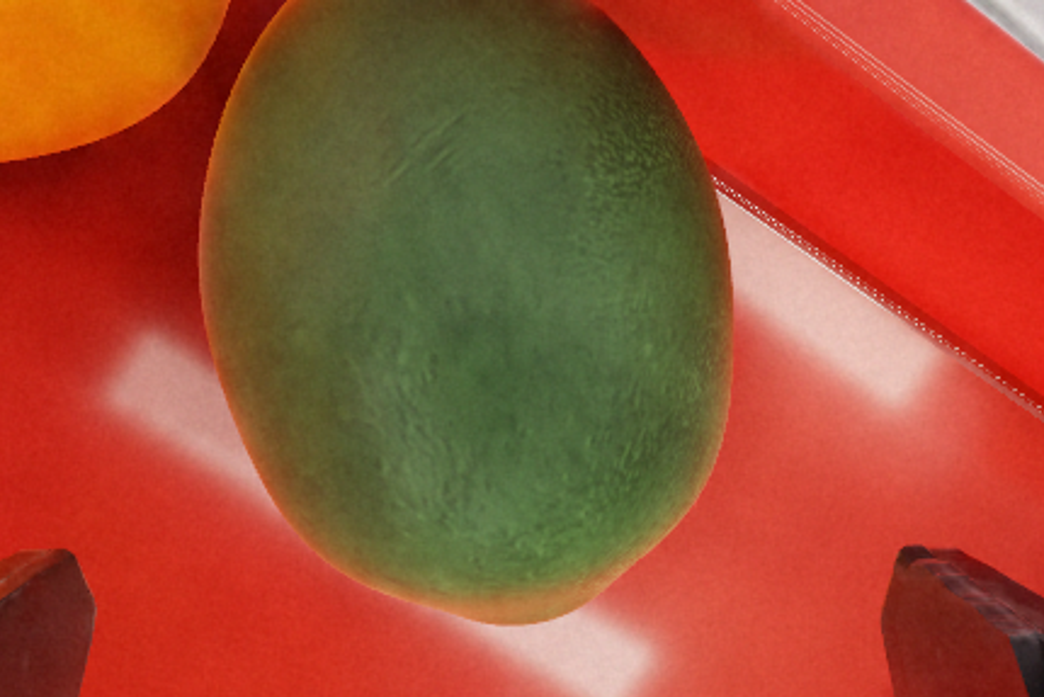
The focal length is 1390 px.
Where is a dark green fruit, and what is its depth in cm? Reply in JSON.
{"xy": [472, 341], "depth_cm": 14.9}
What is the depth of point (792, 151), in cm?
18.6
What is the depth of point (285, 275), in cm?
15.3
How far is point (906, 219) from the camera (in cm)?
18.5
